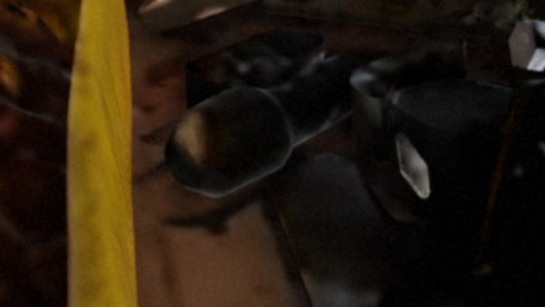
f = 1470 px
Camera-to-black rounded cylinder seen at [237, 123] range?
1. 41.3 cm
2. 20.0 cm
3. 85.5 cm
1. 41.3 cm
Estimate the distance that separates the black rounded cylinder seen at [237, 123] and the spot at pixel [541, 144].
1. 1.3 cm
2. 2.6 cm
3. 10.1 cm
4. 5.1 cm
3. 10.1 cm
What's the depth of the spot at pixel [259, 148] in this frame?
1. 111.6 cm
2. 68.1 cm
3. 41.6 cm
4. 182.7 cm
3. 41.6 cm
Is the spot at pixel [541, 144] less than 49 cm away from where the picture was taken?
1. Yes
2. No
1. Yes
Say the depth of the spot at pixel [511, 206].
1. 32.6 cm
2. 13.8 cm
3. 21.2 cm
1. 32.6 cm
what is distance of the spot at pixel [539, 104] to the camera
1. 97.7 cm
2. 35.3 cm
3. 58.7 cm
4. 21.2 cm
2. 35.3 cm
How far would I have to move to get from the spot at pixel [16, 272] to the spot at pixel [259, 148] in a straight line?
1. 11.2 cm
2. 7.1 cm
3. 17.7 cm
1. 11.2 cm
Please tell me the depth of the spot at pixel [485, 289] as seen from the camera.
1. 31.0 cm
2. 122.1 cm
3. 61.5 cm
1. 31.0 cm
